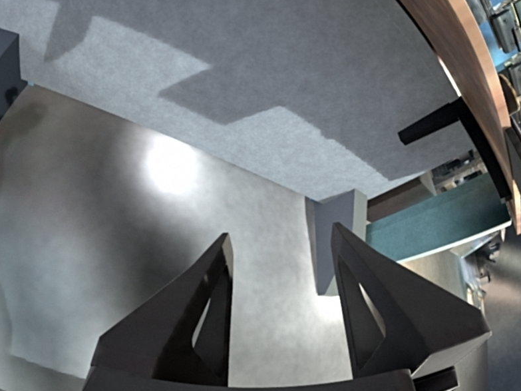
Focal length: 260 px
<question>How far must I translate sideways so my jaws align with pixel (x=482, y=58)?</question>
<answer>0.23m to the right</answer>
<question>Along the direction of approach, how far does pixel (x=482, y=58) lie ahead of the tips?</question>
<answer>~0.15m</answer>
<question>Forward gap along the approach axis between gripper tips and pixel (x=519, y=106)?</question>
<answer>~0.18m</answer>
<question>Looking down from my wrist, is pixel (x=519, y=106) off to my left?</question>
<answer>No</answer>
